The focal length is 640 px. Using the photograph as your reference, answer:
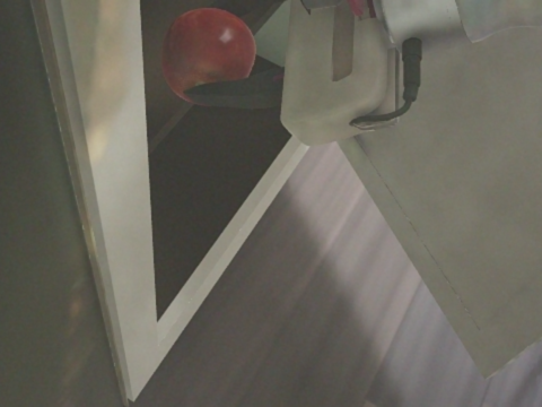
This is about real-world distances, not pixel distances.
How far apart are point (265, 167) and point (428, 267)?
0.276 m

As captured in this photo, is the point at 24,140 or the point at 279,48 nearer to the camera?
the point at 24,140

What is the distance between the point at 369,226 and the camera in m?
1.071

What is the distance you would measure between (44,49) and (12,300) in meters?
0.161

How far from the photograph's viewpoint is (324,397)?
0.903 meters

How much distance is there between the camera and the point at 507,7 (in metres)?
0.401

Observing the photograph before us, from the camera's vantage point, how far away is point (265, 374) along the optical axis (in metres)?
0.910

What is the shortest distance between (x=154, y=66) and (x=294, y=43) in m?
0.238

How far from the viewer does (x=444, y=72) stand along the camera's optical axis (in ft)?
2.329

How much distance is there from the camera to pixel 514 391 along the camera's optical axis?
0.946 meters

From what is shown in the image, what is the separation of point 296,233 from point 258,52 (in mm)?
313

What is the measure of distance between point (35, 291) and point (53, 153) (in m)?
0.104

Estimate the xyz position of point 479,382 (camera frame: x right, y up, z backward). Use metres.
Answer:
(0.306, -0.263, -0.946)

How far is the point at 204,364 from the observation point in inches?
35.66

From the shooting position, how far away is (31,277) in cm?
37.2

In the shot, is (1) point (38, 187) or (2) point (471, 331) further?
(2) point (471, 331)

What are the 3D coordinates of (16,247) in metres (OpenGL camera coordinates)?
(-0.138, -0.024, -0.339)

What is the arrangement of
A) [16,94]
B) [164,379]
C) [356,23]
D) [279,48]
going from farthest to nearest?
[279,48] → [164,379] → [356,23] → [16,94]

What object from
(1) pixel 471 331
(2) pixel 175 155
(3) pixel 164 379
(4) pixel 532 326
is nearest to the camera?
(4) pixel 532 326

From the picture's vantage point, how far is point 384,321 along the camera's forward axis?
980 millimetres

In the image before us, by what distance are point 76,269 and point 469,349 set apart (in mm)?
573

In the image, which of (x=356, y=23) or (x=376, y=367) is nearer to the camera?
(x=356, y=23)

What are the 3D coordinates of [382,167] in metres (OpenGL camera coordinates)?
(0.155, 0.050, -0.893)
